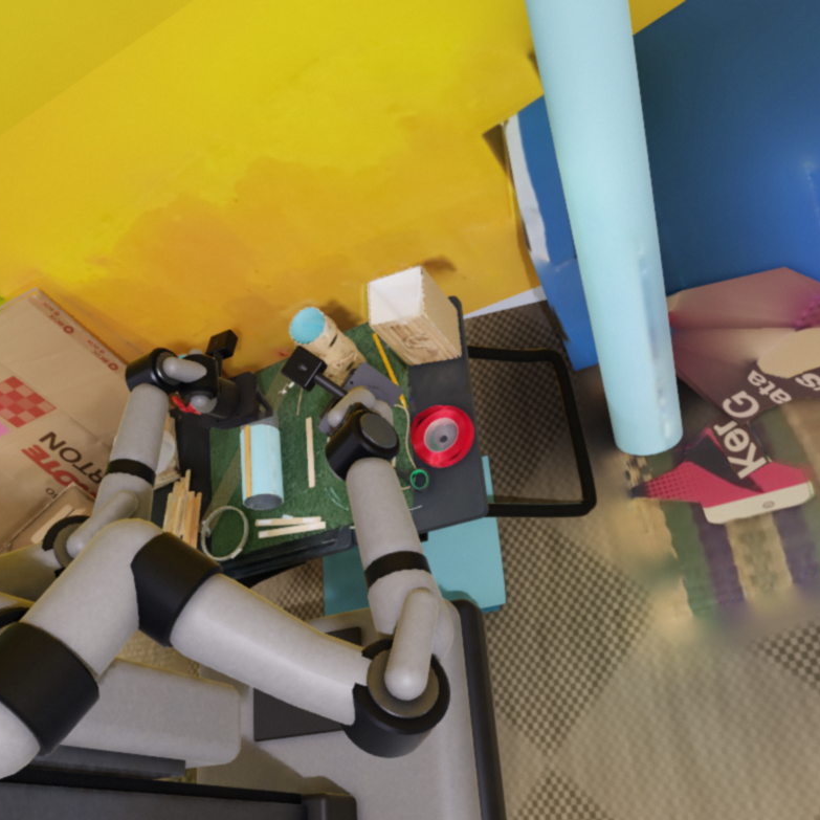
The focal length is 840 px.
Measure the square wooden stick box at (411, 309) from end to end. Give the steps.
Physical size: about 15.6 cm
Edges: (405, 269), (420, 364)
Size in pixels = sqrt((420 - 405)^2 + (364 - 269)^2) = 96 px
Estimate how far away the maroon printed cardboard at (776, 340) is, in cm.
125.7
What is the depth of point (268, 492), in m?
1.35
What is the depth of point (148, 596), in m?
0.72
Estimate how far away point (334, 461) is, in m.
0.89
